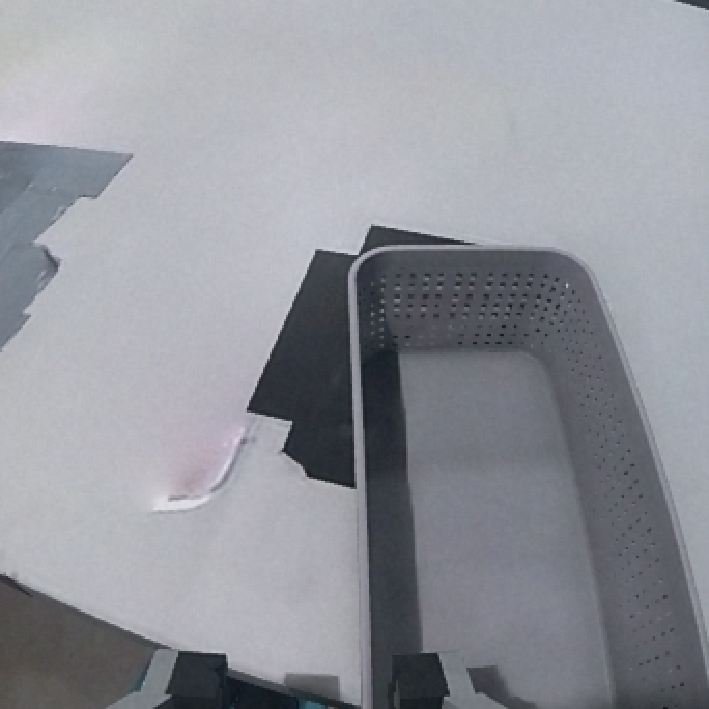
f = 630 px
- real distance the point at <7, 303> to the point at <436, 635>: 235 mm
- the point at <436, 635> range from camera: 183 mm
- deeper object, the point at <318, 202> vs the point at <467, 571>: The point at <318, 202>
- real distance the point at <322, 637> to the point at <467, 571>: 51 mm
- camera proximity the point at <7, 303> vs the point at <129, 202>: The point at <7, 303>
